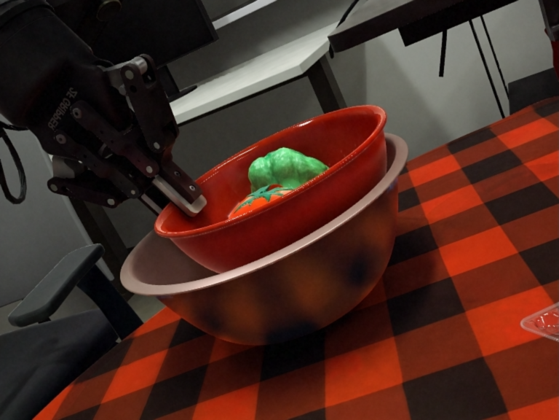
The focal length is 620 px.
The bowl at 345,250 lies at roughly 33 cm from the camera.
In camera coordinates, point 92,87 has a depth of 40 cm.
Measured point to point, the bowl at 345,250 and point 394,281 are 8 cm apart.
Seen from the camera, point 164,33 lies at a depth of 228 cm.
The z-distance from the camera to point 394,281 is 39 cm.
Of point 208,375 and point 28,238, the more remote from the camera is point 28,238.
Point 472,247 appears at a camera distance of 39 cm.
